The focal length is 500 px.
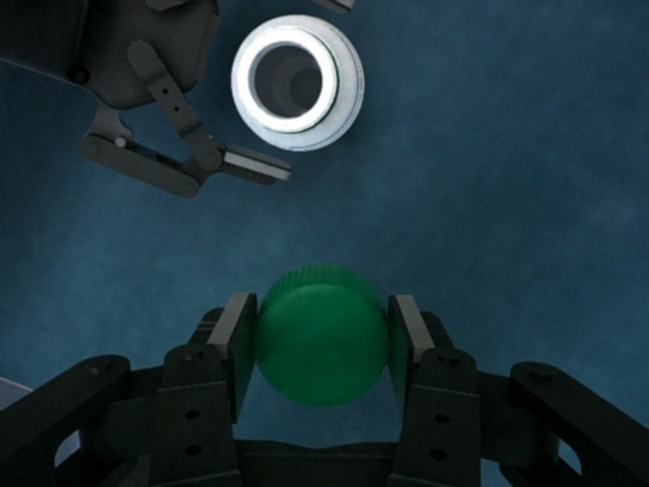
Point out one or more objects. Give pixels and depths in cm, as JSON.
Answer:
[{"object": "white bottle", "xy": [292, 97], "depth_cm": 35.2}, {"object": "green cap", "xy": [318, 312], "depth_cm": 14.3}]

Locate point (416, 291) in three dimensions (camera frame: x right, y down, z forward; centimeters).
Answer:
(7.3, 3.8, 39.8)

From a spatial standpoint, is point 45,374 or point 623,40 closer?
point 623,40

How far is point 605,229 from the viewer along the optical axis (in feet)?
1.251

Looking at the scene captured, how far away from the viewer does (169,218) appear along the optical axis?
0.385 metres

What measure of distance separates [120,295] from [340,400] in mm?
305

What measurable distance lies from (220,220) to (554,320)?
27.8cm

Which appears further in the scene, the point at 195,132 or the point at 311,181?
the point at 311,181

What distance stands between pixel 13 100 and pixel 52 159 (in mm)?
48

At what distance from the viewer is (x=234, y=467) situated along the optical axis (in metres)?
0.070

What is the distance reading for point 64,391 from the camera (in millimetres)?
97

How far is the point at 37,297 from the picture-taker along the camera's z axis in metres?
0.405

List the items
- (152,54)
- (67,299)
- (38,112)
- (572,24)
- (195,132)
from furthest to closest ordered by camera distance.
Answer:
(67,299), (38,112), (572,24), (195,132), (152,54)

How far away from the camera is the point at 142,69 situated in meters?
0.224

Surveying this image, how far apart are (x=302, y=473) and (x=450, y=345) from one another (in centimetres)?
6.3

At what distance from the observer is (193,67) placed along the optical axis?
9.37 inches

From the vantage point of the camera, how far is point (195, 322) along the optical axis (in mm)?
409

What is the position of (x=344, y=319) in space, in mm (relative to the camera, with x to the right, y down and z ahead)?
(6, 22, 143)
